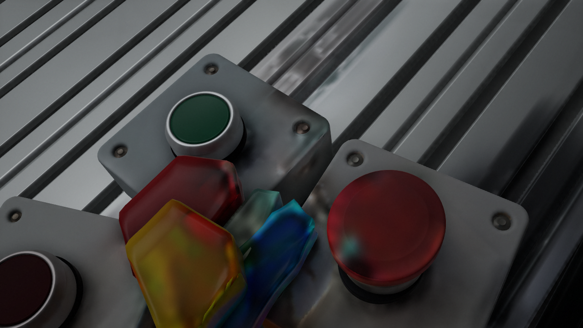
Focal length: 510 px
Question: How far is the spot at column 279, row 322 away from the toy at column 219, row 258? (in centimetres) Number only.
Answer: 3.3

Question: How far is the spot at column 251, row 111 located from the spot at column 289, row 158? (in centimetres) Number only.
Answer: 2.9

Question: How far off is the toy at column 219, row 258 from whoever took this picture? (in centimetres) Number only.
Answer: 14.4

Question: camera to the spot at column 289, row 158 distance pls
(in centimetres) Number only.
Answer: 19.8

Question: Does the spot at column 251, row 111 or the spot at column 198, row 174 sit farther from the camera?
Answer: spot at column 251, row 111

